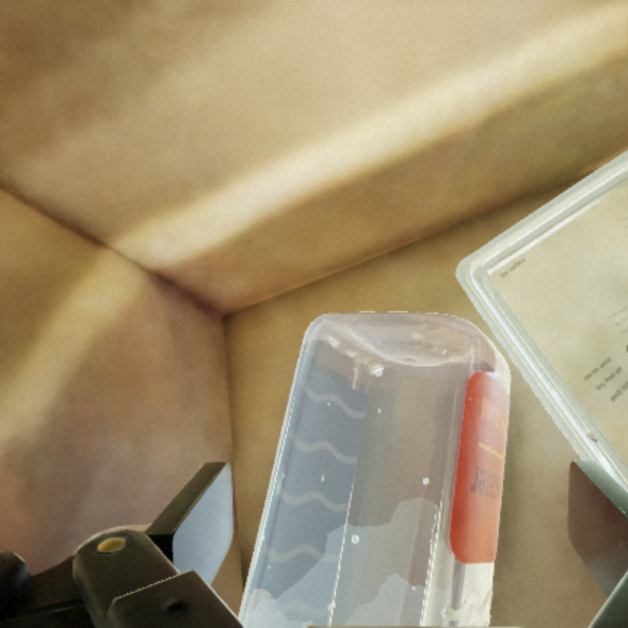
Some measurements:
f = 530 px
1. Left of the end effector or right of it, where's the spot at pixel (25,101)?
Confirmed: left.
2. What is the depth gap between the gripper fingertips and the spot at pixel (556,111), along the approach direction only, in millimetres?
48 millimetres or so.
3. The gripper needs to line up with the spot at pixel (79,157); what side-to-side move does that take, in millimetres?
98 millimetres to the left or so.
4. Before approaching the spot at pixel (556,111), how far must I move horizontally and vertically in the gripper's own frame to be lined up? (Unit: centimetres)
The sideways and vertical offset from the gripper's axis to the spot at pixel (556,111) is 5.6 centimetres to the right and 11.2 centimetres up.
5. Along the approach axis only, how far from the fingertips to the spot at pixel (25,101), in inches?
Close to 0.2 inches.
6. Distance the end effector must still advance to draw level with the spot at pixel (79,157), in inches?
0.9 inches from the fingertips.
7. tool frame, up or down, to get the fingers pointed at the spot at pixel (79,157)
For pointing at the spot at pixel (79,157), the required vertical shift in the gripper's frame is up.
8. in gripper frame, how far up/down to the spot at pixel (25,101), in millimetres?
The gripper's vertical error to the spot at pixel (25,101), expressed in its own frame, is 103 millimetres up.
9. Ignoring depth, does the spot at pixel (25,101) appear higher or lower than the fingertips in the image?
The spot at pixel (25,101) is higher in the image.
